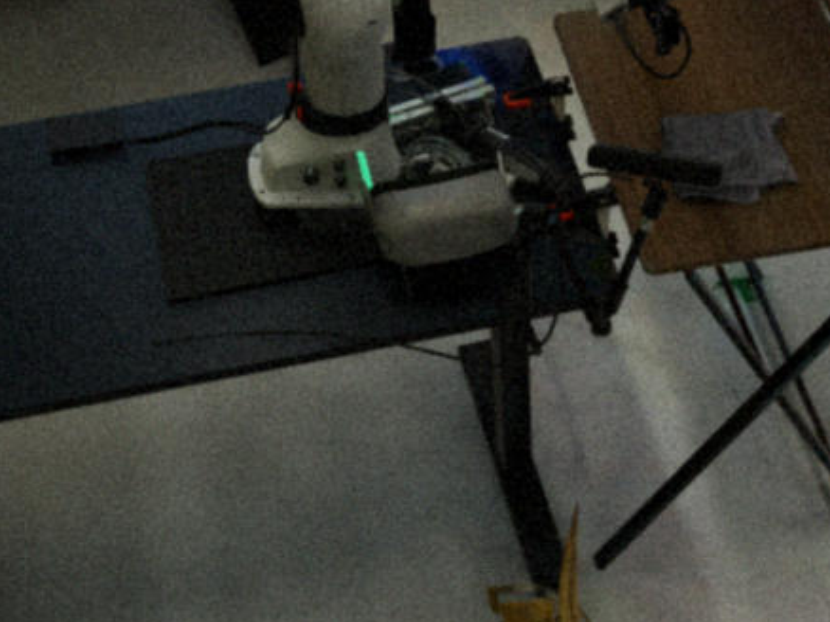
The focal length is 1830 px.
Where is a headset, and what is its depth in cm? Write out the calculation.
Pixel: (429, 232)
Endpoints: (373, 226), (511, 197)
Span in the image = √((511 - 373)² + (226 - 197)²) = 141 px
Real span ≈ 19.4 cm
Depth = focal length · real span / span in the image = 1830 · 19.4 / 141 = 251.8 cm
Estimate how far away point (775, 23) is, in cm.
307.2
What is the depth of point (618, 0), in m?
2.35
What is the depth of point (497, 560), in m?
3.22
